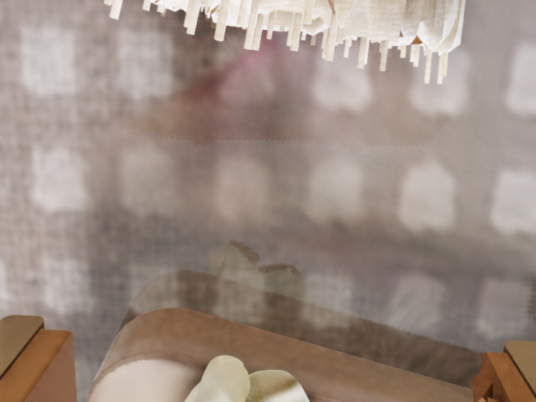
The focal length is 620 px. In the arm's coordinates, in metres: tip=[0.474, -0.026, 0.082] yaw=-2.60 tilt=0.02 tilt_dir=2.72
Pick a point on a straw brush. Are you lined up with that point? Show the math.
Straw brush: at (433, 28)
Going straight down, the gripper lands at: (276, 191)
Offset right in the image ≈ 0.017 m
Offset up in the image ≈ 0.035 m
Image right, in the arm's axes = (cos(yaw), sin(yaw)) = (cos(-2.60), sin(-2.60)) = (-0.857, -0.516)
Image up, in the arm's axes = (-sin(yaw), cos(yaw)) = (0.516, -0.857)
Move = offset right * image right + offset up * image up = 0.017 * (-0.857, -0.516) + 0.035 * (0.516, -0.857) = (0.003, -0.039) m
New position = tip + move = (0.474, -0.026) + (0.003, -0.039) = (0.477, -0.065) m
Distance to move = sqrt(0.003^2 + (-0.039)^2) = 0.039 m
Lined up (within 0.02 m)? 0.039 >= 0.02, so no
